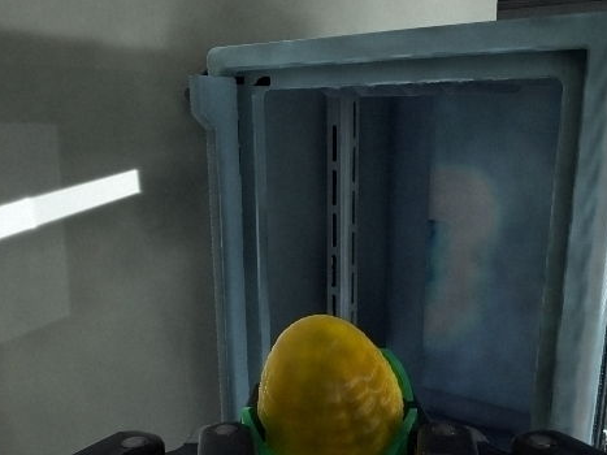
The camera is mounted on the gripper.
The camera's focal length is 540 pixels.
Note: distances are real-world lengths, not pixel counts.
Euclidean distance the point at (x=371, y=3) to the point at (x=284, y=399)	41.1 cm.
dist the point at (x=425, y=381) to the point at (x=582, y=284)	25.0 cm.
sensor-to-point at (x=284, y=399) distance	11.7 cm.
farthest of the point at (x=508, y=341) and the point at (x=582, y=284)	The point at (x=508, y=341).
real distance the point at (x=508, y=341) to the point at (x=328, y=47)	25.2 cm.
depth reading for the point at (x=328, y=47)	21.9 cm.
camera depth of the point at (x=371, y=3)	45.5 cm.
lens-to-point at (x=425, y=381) distance	41.2 cm.
